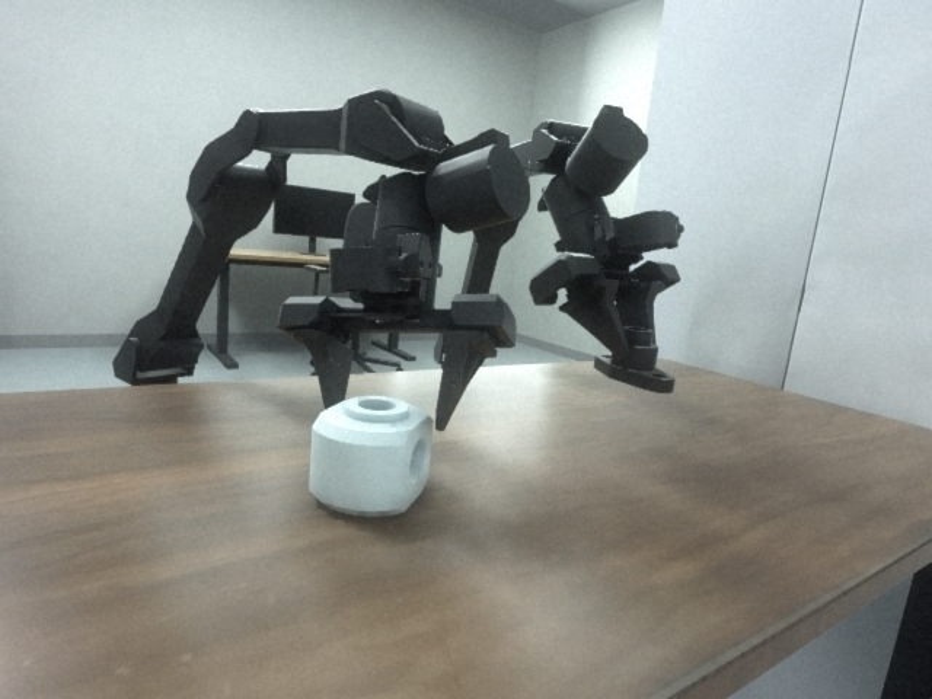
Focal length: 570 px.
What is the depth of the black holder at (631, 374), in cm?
56.0
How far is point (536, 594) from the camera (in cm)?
33.2
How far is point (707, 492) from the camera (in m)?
0.51
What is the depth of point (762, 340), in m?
1.06
